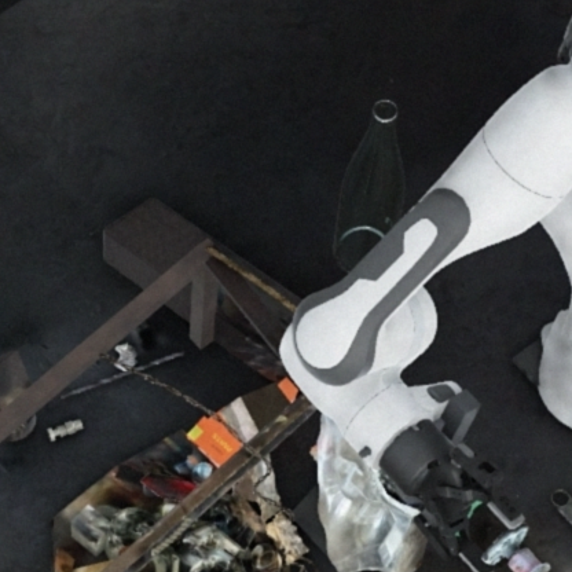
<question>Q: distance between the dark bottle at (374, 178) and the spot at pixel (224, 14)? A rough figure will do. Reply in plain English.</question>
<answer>It comes to 0.5 metres.</answer>
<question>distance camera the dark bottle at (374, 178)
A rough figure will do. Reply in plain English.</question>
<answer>Around 3.5 metres.</answer>
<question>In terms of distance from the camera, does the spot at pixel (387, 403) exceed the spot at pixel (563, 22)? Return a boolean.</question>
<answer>False</answer>
